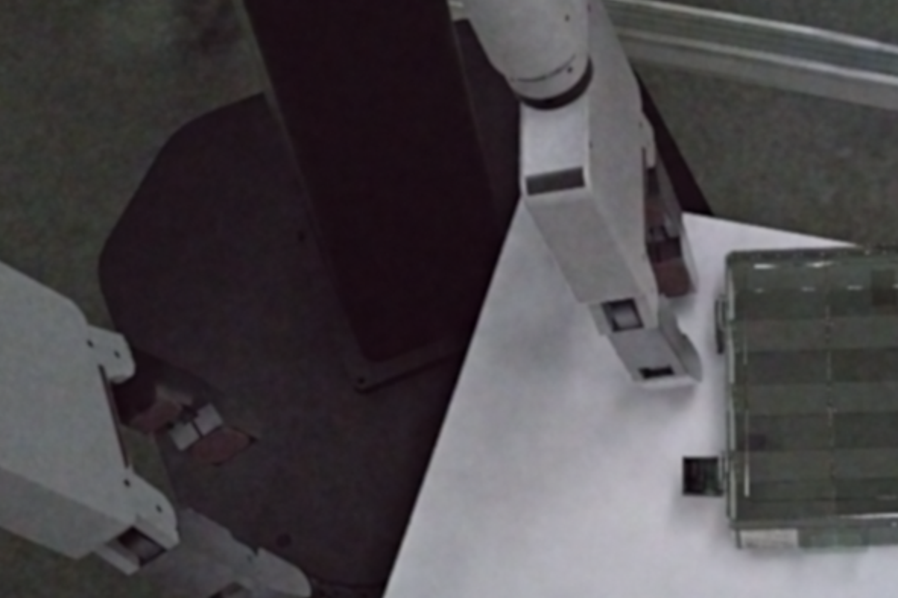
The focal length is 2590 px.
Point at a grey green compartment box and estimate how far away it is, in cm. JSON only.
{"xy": [790, 434], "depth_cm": 160.2}
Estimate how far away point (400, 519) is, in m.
2.134
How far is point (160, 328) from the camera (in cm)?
225.6
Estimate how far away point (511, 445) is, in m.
1.670
